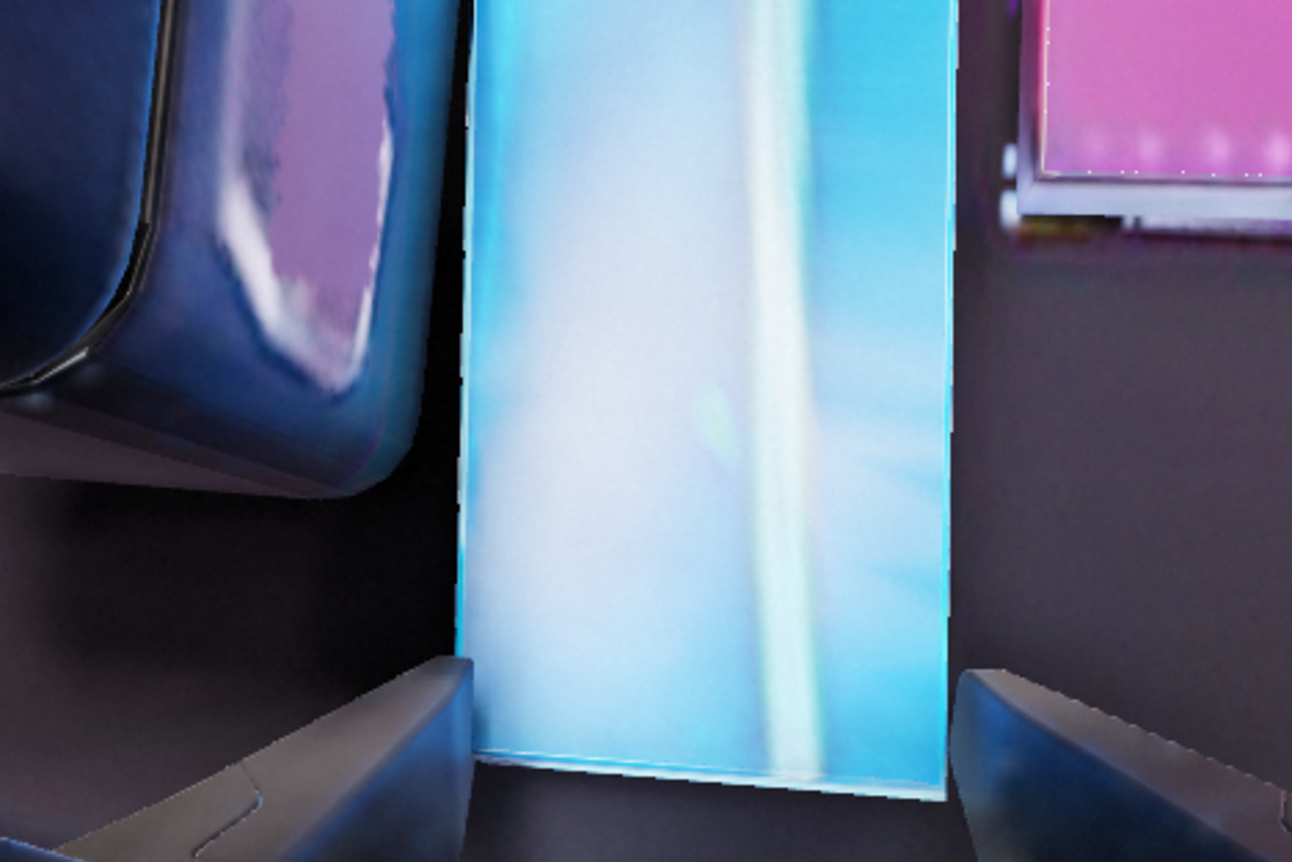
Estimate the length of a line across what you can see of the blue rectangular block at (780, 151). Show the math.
True size ≈ 5.1 cm
Opposite edges: (465, 146), (955, 154)
Size in pixels = √((955 - 465)² + (154 - 146)²) = 490 px
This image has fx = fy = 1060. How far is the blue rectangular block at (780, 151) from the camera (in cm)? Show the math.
Distance = focal length · true size / size in pixels = 1060 · 5.1 / 490 = 11.0 cm
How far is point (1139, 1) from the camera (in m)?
0.108
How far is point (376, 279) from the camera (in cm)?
9.9
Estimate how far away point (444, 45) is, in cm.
11.6
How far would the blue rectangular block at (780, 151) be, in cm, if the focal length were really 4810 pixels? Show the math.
Distance = focal length · true size / size in pixels = 4810 · 5.1 / 490 = 50.1 cm
